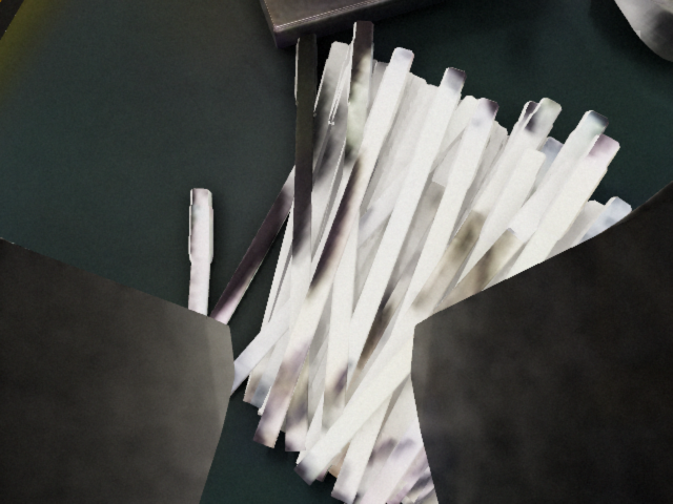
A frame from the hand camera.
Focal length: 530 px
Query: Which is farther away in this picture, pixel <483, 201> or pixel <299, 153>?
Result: pixel <299, 153>
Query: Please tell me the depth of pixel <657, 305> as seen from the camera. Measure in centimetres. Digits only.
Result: 2.7
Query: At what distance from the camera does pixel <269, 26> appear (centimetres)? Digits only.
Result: 29.5
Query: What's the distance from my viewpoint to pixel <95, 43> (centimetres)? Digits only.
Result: 29.8
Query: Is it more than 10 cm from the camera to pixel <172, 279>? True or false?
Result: true
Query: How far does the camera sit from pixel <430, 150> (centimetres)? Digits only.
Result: 23.5
